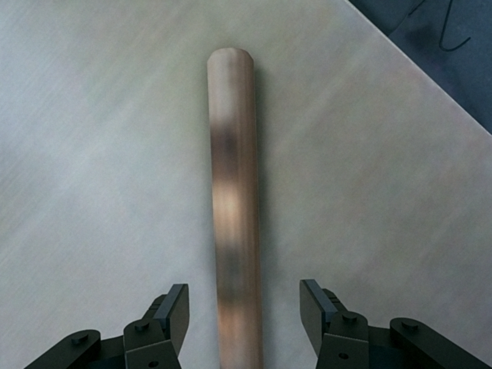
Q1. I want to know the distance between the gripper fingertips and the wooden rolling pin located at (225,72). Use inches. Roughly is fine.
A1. 5 in away.

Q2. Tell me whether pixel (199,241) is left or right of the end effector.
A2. Pretty sure it's left.

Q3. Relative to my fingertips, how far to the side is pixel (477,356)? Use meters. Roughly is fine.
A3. Around 0.16 m right.

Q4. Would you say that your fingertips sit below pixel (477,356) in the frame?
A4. No.

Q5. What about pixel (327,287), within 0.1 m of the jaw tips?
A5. Yes

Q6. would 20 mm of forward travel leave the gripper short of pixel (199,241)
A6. Yes

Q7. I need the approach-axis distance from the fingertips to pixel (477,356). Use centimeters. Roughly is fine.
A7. Pixel (477,356): 4 cm.

